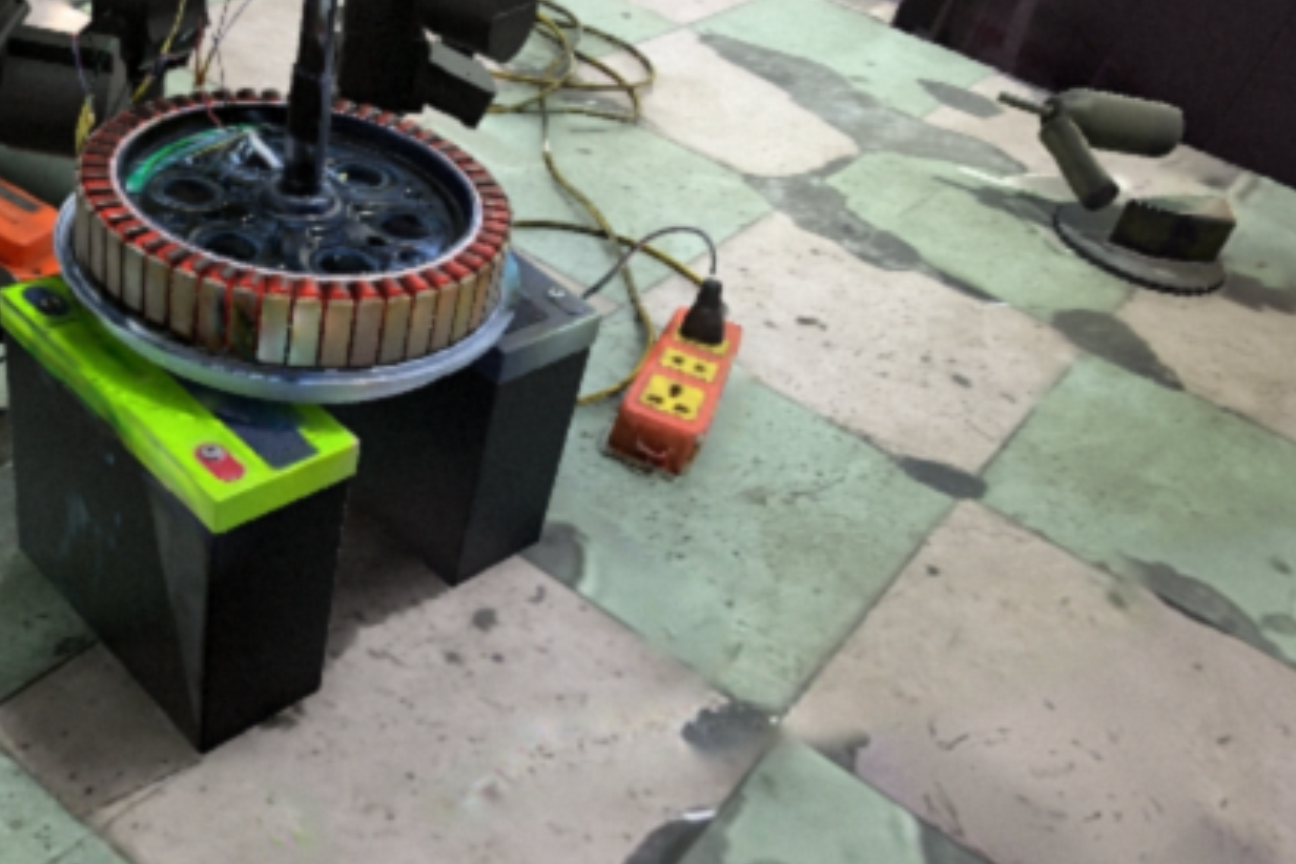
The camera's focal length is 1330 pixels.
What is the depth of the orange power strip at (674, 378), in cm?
92.3
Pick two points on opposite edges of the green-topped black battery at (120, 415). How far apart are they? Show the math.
Actual size ≈ 23.2 cm
Opposite edges: (8, 287), (324, 649)
Apparent size = √((324 - 8)² + (649 - 287)²) = 481 px
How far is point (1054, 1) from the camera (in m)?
1.590
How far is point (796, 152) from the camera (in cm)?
135.0
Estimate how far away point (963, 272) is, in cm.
121.3
